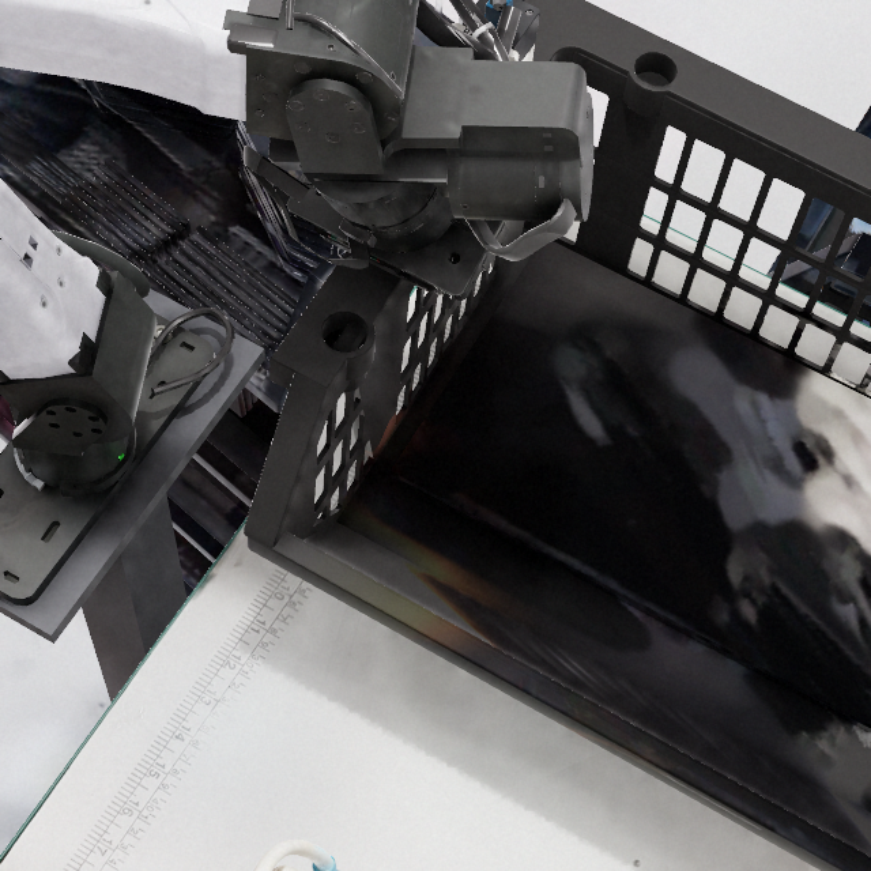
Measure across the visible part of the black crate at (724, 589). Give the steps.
Real span ≈ 35.6 cm
Opposite edges: (521, 702), (844, 126)
Span in pixels = √((844 - 521)² + (702 - 126)²) = 660 px
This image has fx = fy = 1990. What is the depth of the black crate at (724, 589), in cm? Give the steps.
Depth = focal length × real span / span in pixels = 1990 × 35.6 / 660 = 107.3 cm
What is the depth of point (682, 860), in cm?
108.3
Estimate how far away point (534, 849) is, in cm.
108.3
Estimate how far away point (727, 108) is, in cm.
107.8
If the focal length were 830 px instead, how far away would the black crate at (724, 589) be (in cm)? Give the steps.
Depth = focal length × real span / span in pixels = 830 × 35.6 / 660 = 44.8 cm
